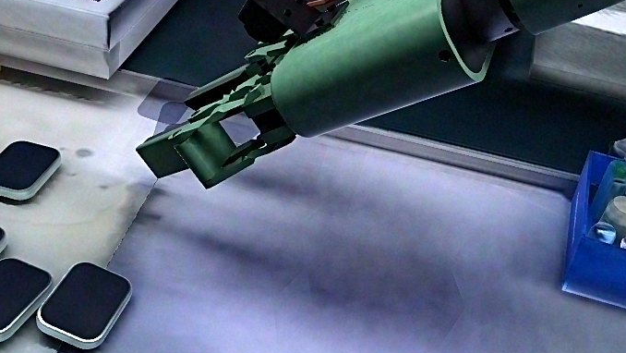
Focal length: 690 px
Input: Tell me how far into the scene the surface at column 30, row 141 sits, measured from the camera. Measure in cm. Tell me briefly.
Output: It's 48.3 cm away.
Input: Let me know how far beyond the surface at column 165, row 155 the surface at column 499, row 62 sits along the viewing direction. Measure in cm. Tell me briefly.
Output: by 23.8 cm
Input: Work out which of the surface at column 51, row 291 and the surface at column 528, row 90 is closer to the camera. Tell me briefly.
Output: The surface at column 51, row 291 is nearer.
Input: Could you estimate how far the surface at column 44, row 23 is from the camera (cm)? Tell me briefly.
Output: Depth: 48.5 cm.
Input: Compute the norm of the vector from the surface at column 528, row 90 to the surface at column 44, row 23. Measure in cm. Tell me briefly.
Output: 39.4 cm
Input: The surface at column 397, row 42 is how far from the camera (cm)? Tell me briefly.
Output: 28.2 cm.
